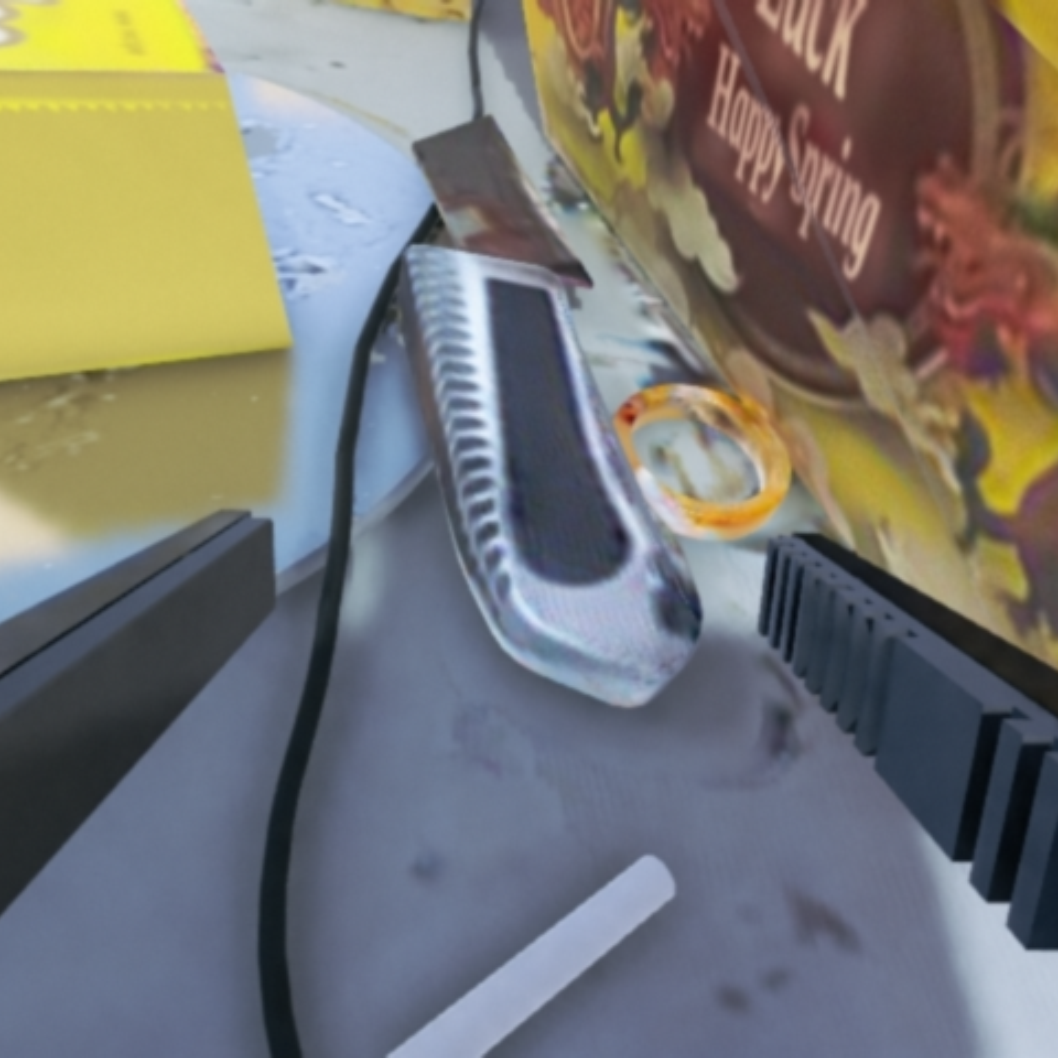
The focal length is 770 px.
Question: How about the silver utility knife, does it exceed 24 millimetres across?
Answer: yep

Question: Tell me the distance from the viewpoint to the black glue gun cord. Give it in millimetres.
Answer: approx. 111 millimetres

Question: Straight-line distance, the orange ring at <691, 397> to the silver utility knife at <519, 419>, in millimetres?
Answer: approx. 58 millimetres

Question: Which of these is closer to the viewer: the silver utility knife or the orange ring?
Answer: the silver utility knife

